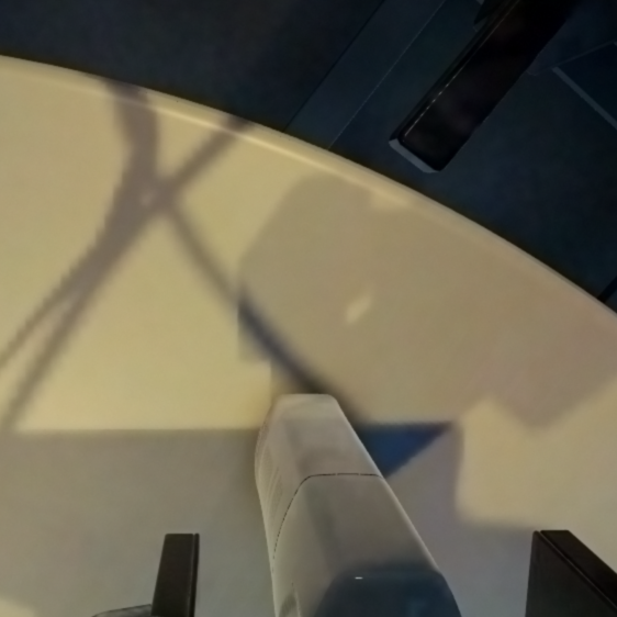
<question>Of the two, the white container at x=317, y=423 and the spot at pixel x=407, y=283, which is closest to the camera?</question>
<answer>Measured from the camera, the closer of the white container at x=317, y=423 and the spot at pixel x=407, y=283 is the white container at x=317, y=423.</answer>
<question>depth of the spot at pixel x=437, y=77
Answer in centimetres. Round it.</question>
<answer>The camera sees the spot at pixel x=437, y=77 at a depth of 127 cm.</answer>
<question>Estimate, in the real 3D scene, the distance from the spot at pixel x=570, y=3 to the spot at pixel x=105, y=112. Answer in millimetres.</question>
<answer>The real-world distance between the spot at pixel x=570, y=3 and the spot at pixel x=105, y=112 is approximately 175 mm.</answer>
